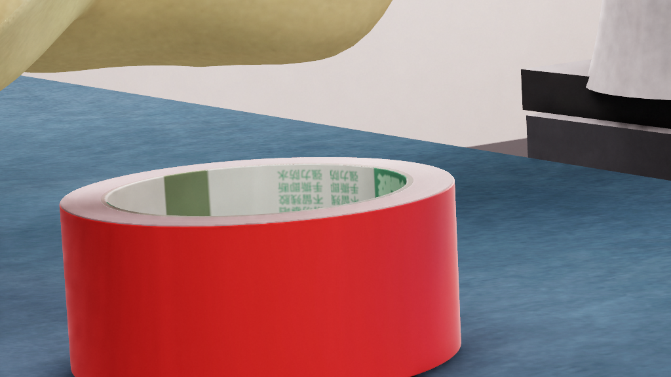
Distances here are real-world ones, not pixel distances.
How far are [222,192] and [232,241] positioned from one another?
9.2cm

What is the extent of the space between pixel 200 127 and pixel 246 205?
1.373 feet

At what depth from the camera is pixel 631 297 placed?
725 millimetres

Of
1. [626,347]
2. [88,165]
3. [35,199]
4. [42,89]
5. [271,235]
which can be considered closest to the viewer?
[271,235]

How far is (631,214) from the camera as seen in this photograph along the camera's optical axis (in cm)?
85.7

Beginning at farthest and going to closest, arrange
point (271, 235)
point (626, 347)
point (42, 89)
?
point (42, 89) → point (626, 347) → point (271, 235)

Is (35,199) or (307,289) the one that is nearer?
(307,289)

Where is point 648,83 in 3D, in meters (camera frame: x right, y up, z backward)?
(0.130, 0.044, -1.055)

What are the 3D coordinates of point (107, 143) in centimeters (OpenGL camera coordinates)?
(-9.9, 1.9, -109.7)

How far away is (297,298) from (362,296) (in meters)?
0.017

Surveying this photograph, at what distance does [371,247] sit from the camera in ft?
2.071

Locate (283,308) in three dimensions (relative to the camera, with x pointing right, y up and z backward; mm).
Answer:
(-13, -30, -625)

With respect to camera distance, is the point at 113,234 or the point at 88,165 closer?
the point at 113,234

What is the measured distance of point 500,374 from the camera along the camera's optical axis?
643 millimetres

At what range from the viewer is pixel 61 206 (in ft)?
2.174

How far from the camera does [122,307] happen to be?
25.07 inches

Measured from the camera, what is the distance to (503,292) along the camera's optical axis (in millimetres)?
742

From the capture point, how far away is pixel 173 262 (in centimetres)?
62.6

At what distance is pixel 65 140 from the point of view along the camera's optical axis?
111.5cm

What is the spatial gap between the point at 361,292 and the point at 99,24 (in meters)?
0.097

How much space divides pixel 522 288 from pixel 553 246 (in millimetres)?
65

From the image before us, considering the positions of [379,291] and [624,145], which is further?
[624,145]

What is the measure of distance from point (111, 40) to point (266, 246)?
0.216ft
